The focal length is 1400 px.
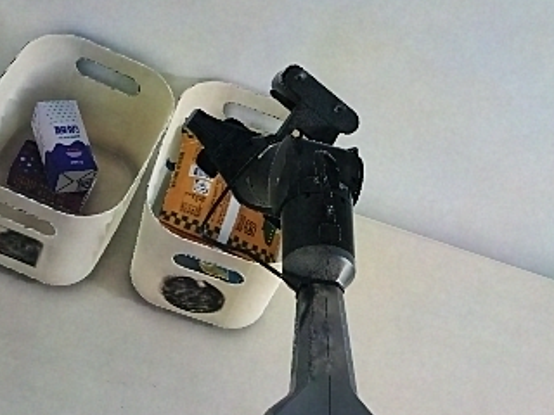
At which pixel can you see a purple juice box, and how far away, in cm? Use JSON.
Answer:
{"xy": [19, 177], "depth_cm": 159.2}

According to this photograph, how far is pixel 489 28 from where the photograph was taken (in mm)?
1489

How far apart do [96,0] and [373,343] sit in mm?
495

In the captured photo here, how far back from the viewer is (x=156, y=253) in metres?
1.489

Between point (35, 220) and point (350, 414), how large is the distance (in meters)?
0.704

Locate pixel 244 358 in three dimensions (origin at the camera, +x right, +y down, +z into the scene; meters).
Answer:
(-0.035, 0.167, 1.553)

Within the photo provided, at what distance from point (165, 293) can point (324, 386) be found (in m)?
0.576

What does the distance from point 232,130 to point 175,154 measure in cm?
43.8

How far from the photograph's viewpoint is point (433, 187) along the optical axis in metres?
1.679

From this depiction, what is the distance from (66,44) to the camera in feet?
5.227

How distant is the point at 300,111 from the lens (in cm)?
120.8

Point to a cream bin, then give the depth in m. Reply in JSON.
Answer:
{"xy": [57, 256], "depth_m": 1.490}

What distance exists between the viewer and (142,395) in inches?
58.58

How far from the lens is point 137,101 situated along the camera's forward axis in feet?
5.322

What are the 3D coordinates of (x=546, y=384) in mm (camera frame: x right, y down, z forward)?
(319, 211, 1649)

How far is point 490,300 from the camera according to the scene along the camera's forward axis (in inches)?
67.29
